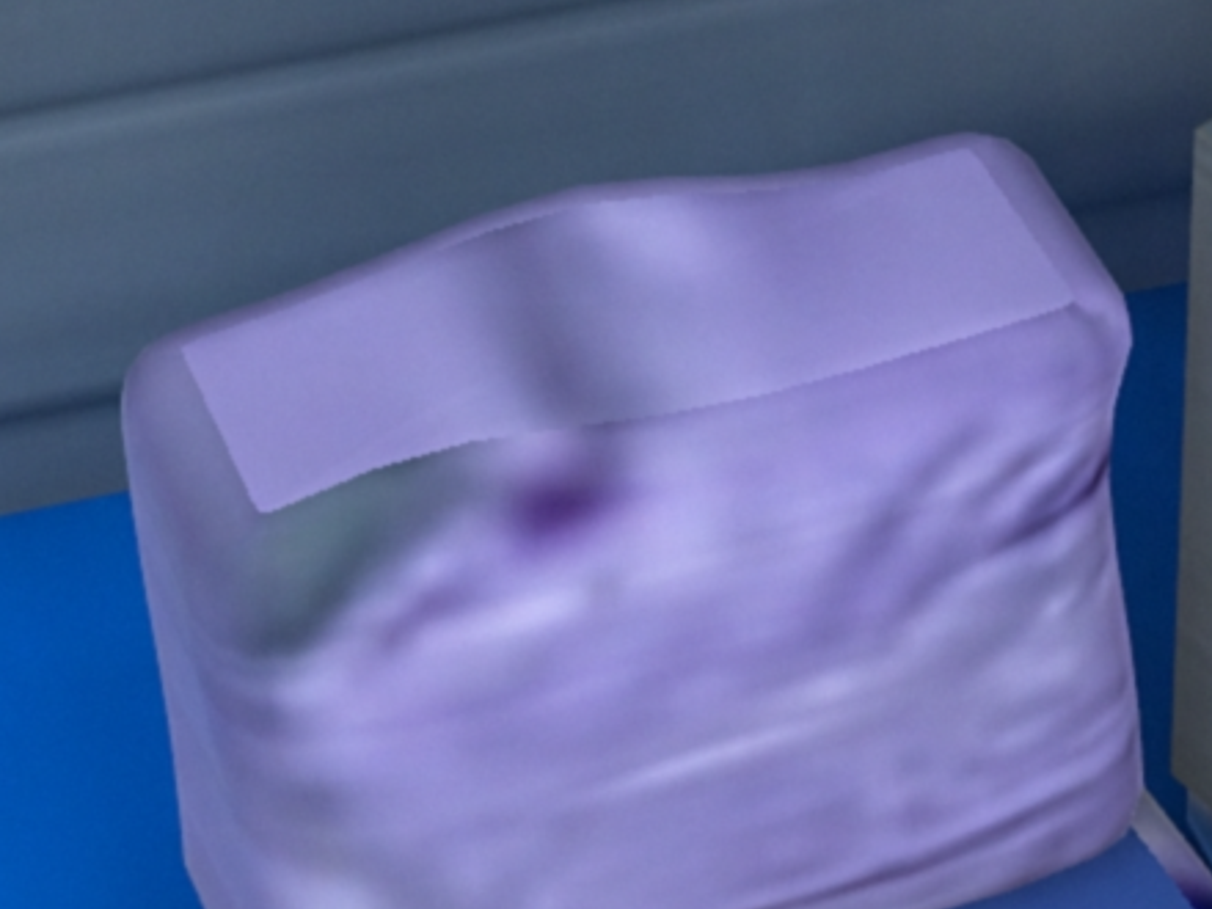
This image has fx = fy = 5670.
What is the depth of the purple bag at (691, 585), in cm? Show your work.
Physical size ≈ 19.4 cm
Endpoints: (160, 665), (1112, 523)
Size in pixels = sqrt((1112 - 160)^2 + (665 - 523)^2) = 963 px
Depth = focal length * physical size / size in pixels = 5670 * 19.4 / 963 = 114.2 cm
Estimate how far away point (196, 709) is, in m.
1.133
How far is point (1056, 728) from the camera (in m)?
1.166
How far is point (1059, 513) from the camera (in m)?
1.133
